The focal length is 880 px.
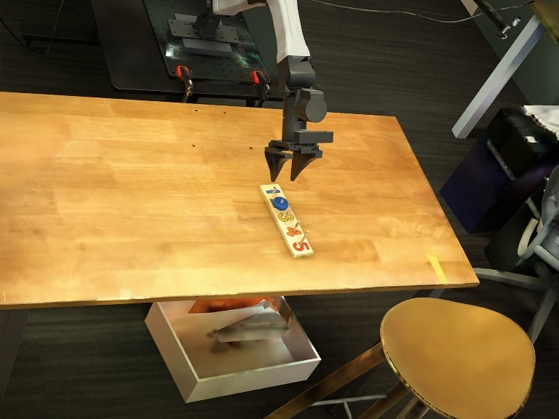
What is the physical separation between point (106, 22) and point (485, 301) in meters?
1.83

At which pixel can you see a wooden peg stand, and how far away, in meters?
[295,247], 2.086 meters

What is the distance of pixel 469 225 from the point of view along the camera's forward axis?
3.61 meters

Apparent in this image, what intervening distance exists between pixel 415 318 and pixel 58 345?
111.7 centimetres

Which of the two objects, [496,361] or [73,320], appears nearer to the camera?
[496,361]

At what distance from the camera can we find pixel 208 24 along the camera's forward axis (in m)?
2.40

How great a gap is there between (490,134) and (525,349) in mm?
1529

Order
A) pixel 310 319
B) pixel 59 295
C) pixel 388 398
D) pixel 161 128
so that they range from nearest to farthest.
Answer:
pixel 59 295 → pixel 161 128 → pixel 388 398 → pixel 310 319

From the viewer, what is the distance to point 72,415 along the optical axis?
8.095 feet

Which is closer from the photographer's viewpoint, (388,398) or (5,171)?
(5,171)

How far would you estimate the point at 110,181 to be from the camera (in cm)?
202.1

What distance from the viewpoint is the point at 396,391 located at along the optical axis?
2448 millimetres

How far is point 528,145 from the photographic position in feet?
10.85

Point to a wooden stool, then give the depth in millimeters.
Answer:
(448,358), 2017 millimeters

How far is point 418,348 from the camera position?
78.21 inches

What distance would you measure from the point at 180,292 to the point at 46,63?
176.5 cm

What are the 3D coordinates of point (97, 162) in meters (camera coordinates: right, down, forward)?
(-0.422, -0.109, 2.043)

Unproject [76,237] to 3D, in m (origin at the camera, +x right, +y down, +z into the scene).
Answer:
(-0.433, 0.060, 1.882)

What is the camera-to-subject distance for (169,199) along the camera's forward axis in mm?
2052
